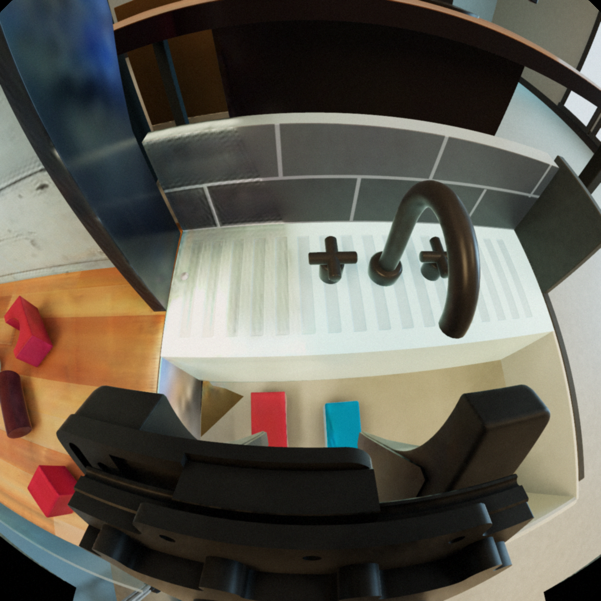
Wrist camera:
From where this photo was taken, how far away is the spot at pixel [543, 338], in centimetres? 20.5 cm.
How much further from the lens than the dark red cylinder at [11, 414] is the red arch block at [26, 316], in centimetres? 3.5 cm.
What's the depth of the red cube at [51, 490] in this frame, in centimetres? 11.0 cm.
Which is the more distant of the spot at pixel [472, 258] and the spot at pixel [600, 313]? The spot at pixel [600, 313].
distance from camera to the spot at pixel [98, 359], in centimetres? 18.6 cm.
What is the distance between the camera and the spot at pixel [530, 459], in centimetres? 19.8 cm.
